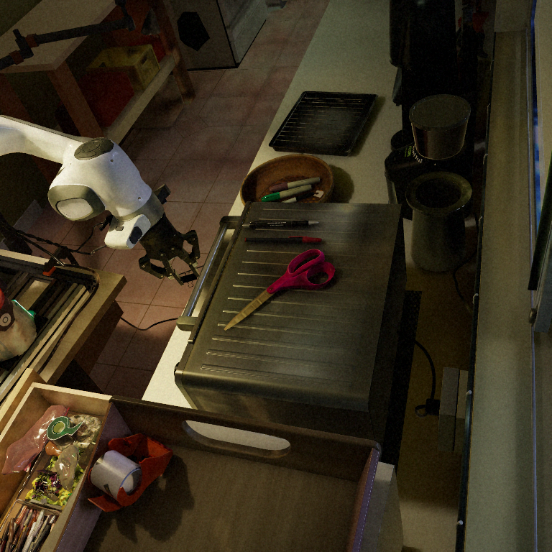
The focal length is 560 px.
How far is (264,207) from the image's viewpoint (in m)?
1.10

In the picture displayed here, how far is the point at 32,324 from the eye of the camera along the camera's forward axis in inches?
59.77

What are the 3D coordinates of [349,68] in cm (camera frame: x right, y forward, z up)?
(24.9, 188.8, 70.1)

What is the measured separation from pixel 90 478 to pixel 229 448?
170 mm

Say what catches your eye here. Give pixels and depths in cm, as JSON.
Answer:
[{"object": "green tape dispenser", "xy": [64, 432], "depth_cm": 130.2}, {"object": "dark metallic container", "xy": [428, 249], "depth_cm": 119.3}, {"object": "red handled scissors", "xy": [297, 277], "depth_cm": 94.1}]

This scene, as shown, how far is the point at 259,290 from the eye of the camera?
96.1 cm

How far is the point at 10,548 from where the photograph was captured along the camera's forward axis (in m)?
1.20

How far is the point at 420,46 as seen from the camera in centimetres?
125.7

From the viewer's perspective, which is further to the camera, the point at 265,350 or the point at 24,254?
the point at 24,254

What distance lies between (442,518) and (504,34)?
98.0cm

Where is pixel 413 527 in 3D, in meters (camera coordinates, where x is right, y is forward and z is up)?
(0.221, 0.896, -0.403)

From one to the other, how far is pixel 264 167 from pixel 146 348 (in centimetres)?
125.1

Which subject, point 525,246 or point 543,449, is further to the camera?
point 525,246

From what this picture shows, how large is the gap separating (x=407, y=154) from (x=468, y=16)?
1.631 feet

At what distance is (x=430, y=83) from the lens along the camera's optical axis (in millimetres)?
1321

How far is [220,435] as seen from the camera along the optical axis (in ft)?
2.42

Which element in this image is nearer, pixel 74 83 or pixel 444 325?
pixel 444 325

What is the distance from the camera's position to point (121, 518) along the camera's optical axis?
0.68m
